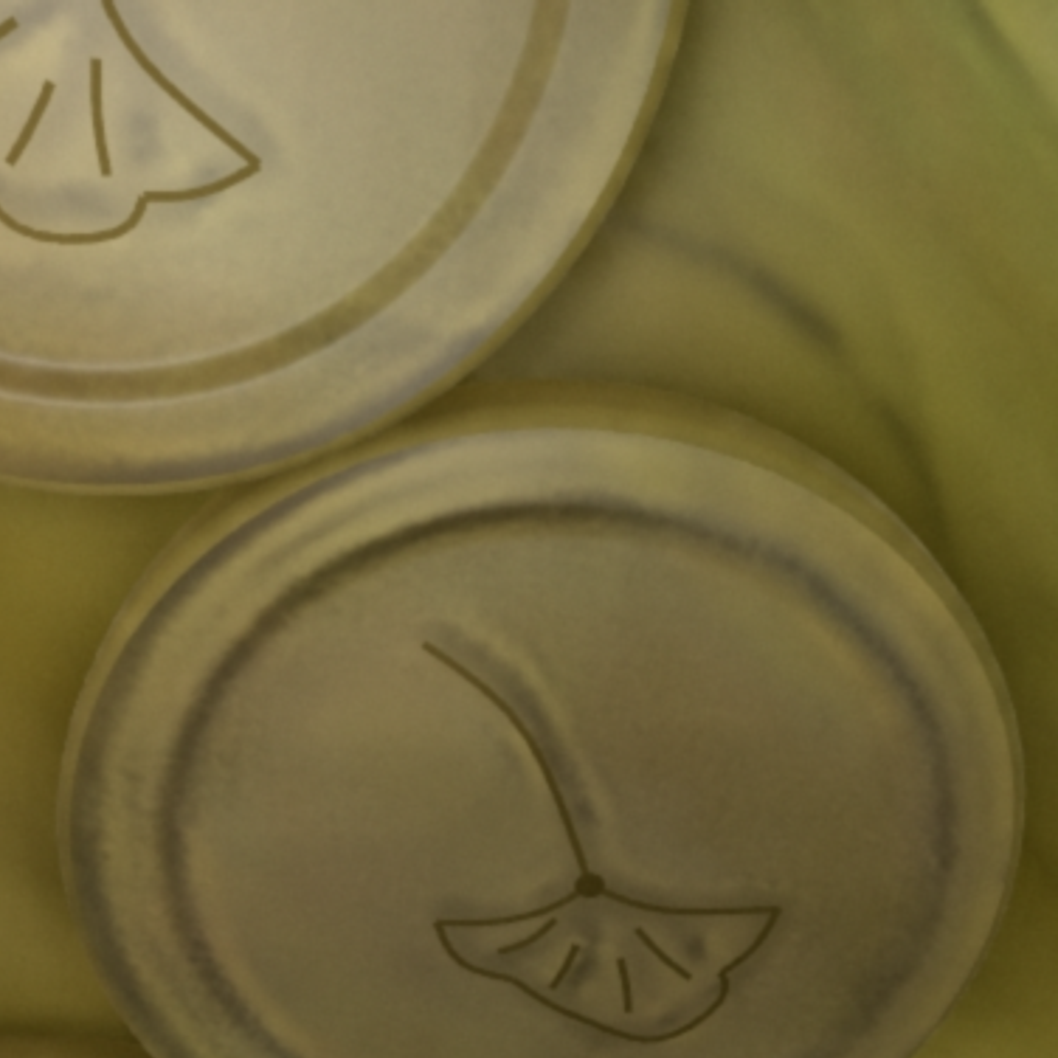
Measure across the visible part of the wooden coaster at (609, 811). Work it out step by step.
Actual size ≈ 7.5 cm
Edge pixels: (65, 751), (1021, 751)
Size in the image = 1021 − 65 = 956 px
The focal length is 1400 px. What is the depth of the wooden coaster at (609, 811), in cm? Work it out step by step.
Depth = focal length × actual size ÷ size in the image = 1400 × 7.5 ÷ 956 = 11.0 cm
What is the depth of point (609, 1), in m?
0.09
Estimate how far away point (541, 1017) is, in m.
0.12
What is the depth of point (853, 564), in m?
0.10
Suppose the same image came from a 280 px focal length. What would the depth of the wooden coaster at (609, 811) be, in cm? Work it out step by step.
Depth = focal length × actual size ÷ size in the image = 280 × 7.5 ÷ 956 = 2.2 cm
